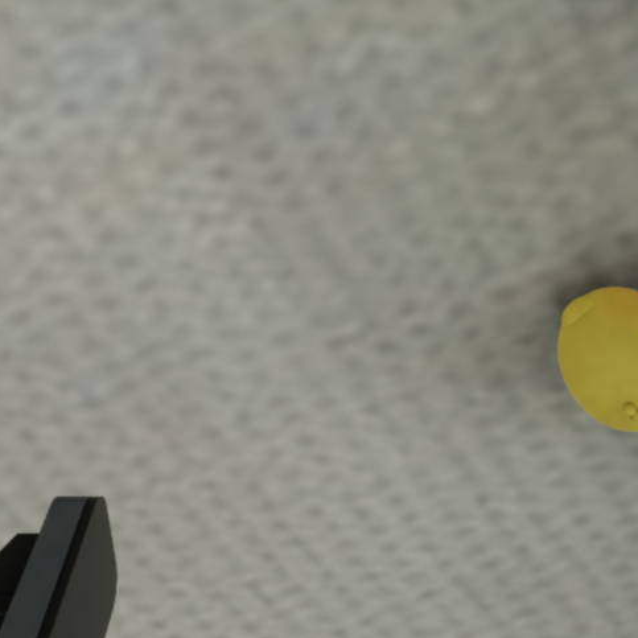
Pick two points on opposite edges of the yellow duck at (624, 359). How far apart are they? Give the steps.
Actual size ≈ 3.5 cm
Edge pixels: (621, 286), (628, 431)
Size in pixels = √((628 − 621)² + (431 − 286)²) = 145 px
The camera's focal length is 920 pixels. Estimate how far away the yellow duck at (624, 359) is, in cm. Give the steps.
Distance from the camera = focal length × actual size ÷ size in pixels = 920 × 3.5 ÷ 145 = 22.2 cm
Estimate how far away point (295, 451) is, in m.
0.265
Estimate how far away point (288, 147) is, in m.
0.222
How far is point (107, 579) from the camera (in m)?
0.144
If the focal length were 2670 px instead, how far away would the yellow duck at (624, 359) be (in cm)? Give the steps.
Distance from the camera = focal length × actual size ÷ size in pixels = 2670 × 3.5 ÷ 145 = 64.4 cm
